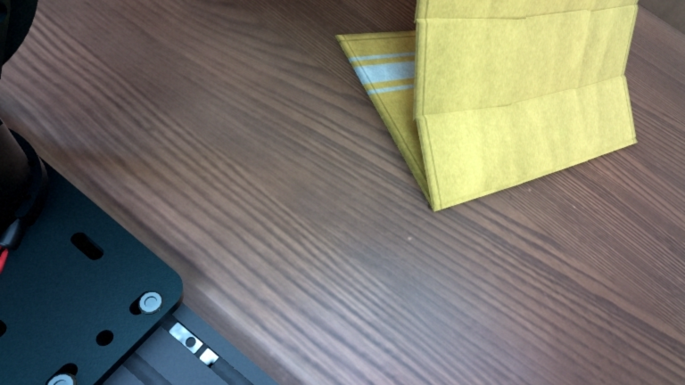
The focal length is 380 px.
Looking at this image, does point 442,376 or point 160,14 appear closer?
point 442,376

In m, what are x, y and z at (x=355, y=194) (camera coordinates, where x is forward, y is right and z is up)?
(0.263, 0.009, -0.002)

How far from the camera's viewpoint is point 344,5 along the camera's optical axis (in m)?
0.369

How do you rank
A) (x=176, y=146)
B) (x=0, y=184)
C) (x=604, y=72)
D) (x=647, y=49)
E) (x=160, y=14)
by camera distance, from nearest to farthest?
(x=0, y=184) < (x=176, y=146) < (x=160, y=14) < (x=604, y=72) < (x=647, y=49)

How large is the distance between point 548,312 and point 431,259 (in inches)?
3.50

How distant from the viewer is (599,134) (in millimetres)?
361

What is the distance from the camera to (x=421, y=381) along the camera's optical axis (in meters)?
0.214

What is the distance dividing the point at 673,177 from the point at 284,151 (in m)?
0.391

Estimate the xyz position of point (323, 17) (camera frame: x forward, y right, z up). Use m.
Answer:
(0.351, -0.018, 0.160)

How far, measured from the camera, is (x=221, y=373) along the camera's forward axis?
176 mm

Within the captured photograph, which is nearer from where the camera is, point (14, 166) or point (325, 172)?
point (14, 166)

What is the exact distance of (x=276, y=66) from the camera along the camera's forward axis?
30.3 cm

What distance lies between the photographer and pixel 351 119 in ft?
0.975

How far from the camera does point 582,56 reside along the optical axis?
0.333 m

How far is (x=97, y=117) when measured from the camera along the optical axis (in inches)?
9.32

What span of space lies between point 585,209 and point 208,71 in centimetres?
32.2

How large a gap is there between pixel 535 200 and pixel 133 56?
1.055ft
